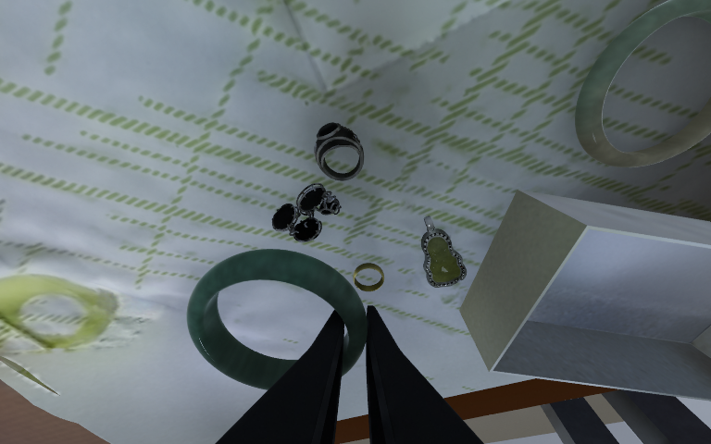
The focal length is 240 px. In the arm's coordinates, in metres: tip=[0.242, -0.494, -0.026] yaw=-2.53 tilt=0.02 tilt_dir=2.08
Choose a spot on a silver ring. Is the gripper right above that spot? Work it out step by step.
Silver ring: pixel (327, 141)
Spot straight below the gripper: (357, 247)
Gap right in the image: about -0.015 m
Gap up in the image: about 0.069 m
Image right, in the arm's axes = (cos(yaw), sin(yaw)) = (cos(-2.53), sin(-2.53)) = (-0.819, -0.574)
Image up, in the arm's axes = (-sin(yaw), cos(yaw)) = (0.574, -0.819)
Move = gap right * image right + gap up * image up = -0.015 * (-0.819, -0.574) + 0.069 * (0.574, -0.819) = (0.052, -0.048) m
New position = tip + move = (0.242, -0.494) + (0.052, -0.048) = (0.294, -0.542) m
Length of the move = sqrt(0.052^2 + (-0.048)^2) = 0.071 m
Lined up (within 0.02 m)? 0.071 >= 0.02, so no
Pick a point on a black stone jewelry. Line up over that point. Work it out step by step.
Black stone jewelry: pixel (281, 215)
Spot straight below the gripper: (357, 247)
Gap right in the image: about -0.045 m
Gap up in the image: about 0.025 m
Image right, in the arm's axes = (cos(yaw), sin(yaw)) = (cos(-2.53), sin(-2.53)) = (-0.819, -0.574)
Image up, in the arm's axes = (-sin(yaw), cos(yaw)) = (0.574, -0.819)
Move = gap right * image right + gap up * image up = -0.045 * (-0.819, -0.574) + 0.025 * (0.574, -0.819) = (0.051, 0.005) m
New position = tip + move = (0.242, -0.494) + (0.051, 0.005) = (0.293, -0.489) m
Length of the move = sqrt(0.051^2 + 0.005^2) = 0.051 m
Lined up before the move (within 0.02 m)? 0.051 >= 0.02, so no
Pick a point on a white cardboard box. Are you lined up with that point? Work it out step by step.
White cardboard box: pixel (555, 289)
Spot straight below the gripper: (357, 247)
Gap right in the image: about 0.139 m
Gap up in the image: about -0.028 m
Image right, in the arm's axes = (cos(yaw), sin(yaw)) = (cos(-2.53), sin(-2.53)) = (-0.819, -0.574)
Image up, in the arm's axes = (-sin(yaw), cos(yaw)) = (0.574, -0.819)
Move = gap right * image right + gap up * image up = 0.139 * (-0.819, -0.574) + (-0.028) * (0.574, -0.819) = (-0.130, -0.057) m
New position = tip + move = (0.242, -0.494) + (-0.130, -0.057) = (0.112, -0.551) m
Length of the move = sqrt((-0.130)^2 + (-0.057)^2) = 0.142 m
Lined up (within 0.02 m)? 0.142 >= 0.02, so no
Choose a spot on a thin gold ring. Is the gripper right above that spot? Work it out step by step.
Thin gold ring: pixel (367, 289)
Spot straight below the gripper: (357, 247)
Gap right in the image: about 0.008 m
Gap up in the image: about -0.032 m
Image right, in the arm's axes = (cos(yaw), sin(yaw)) = (cos(-2.53), sin(-2.53)) = (-0.819, -0.574)
Image up, in the arm's axes = (-sin(yaw), cos(yaw)) = (0.574, -0.819)
Move = gap right * image right + gap up * image up = 0.008 * (-0.819, -0.574) + (-0.032) * (0.574, -0.819) = (-0.025, 0.022) m
New position = tip + move = (0.242, -0.494) + (-0.025, 0.022) = (0.217, -0.472) m
Length of the move = sqrt((-0.025)^2 + 0.022^2) = 0.033 m
Lined up (within 0.02 m)? 0.033 >= 0.02, so no
